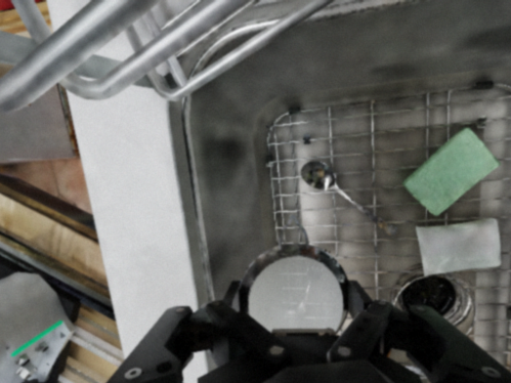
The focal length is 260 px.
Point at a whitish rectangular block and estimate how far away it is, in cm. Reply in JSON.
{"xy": [435, 252], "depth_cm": 38.0}
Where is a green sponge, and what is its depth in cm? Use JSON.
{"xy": [467, 154], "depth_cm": 35.6}
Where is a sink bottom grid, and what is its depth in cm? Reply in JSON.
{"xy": [479, 121], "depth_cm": 35.4}
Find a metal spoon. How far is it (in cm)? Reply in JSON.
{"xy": [315, 172], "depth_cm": 40.1}
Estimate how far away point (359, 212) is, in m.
0.431
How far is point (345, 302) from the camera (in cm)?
18.5
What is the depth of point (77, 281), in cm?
47.4
